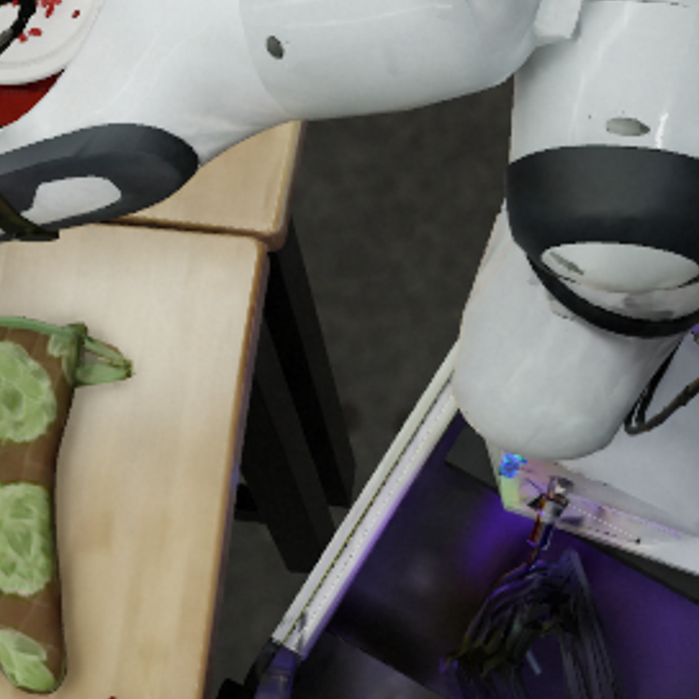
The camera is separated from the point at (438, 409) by 1.6 meters.
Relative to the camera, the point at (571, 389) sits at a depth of 1.3 meters.
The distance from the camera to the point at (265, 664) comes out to 1.6 meters.
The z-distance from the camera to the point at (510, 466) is 1.6 meters.
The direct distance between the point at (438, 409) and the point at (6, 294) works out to 0.3 meters.
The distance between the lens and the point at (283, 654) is 1.6 meters.
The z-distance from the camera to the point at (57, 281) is 1.6 meters.
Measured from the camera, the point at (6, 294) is 1.6 meters away.
